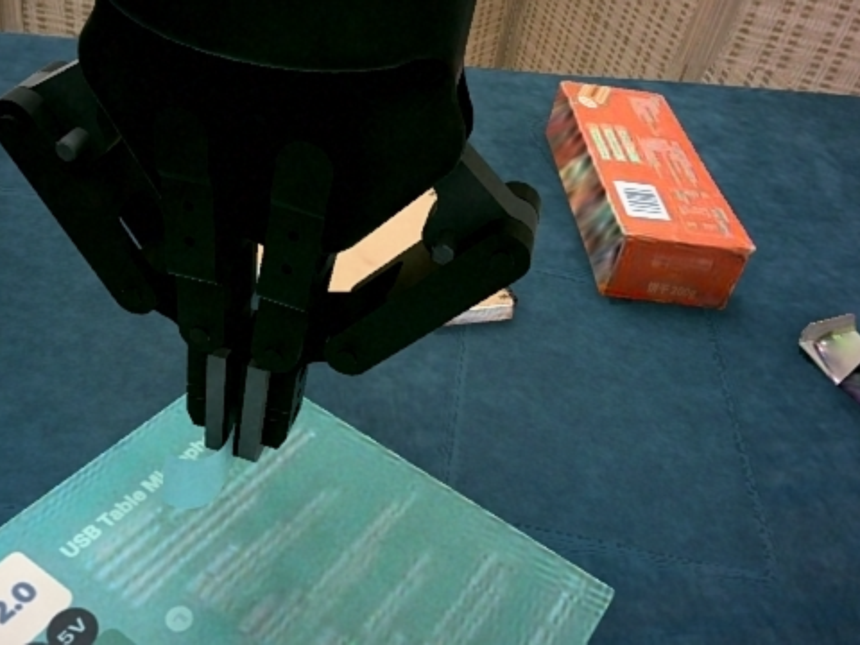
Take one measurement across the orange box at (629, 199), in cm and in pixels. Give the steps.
Physical size ≈ 9.9 cm
Opposite edges: (575, 218), (707, 173)
Size in the image = √((707 − 575)² + (218 − 173)²) = 139 px
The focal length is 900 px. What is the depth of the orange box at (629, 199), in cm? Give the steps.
Depth = focal length × physical size / size in the image = 900 × 9.9 / 139 = 64.1 cm
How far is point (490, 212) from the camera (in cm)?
19.1
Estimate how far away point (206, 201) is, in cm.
19.2
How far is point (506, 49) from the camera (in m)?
1.743
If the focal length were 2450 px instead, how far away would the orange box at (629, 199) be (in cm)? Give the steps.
Depth = focal length × physical size / size in the image = 2450 × 9.9 / 139 = 174.5 cm
